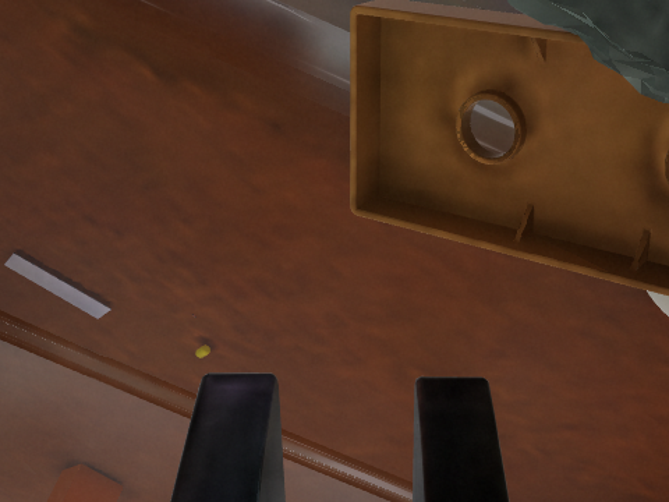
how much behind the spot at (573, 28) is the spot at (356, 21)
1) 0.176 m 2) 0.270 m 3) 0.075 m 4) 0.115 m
3) 0.075 m
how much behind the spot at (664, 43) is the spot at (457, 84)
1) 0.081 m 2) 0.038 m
1) 0.081 m
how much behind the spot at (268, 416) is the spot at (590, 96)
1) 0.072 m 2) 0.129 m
1) 0.072 m
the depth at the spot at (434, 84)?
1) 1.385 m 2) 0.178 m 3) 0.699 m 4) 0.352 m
2) 0.178 m
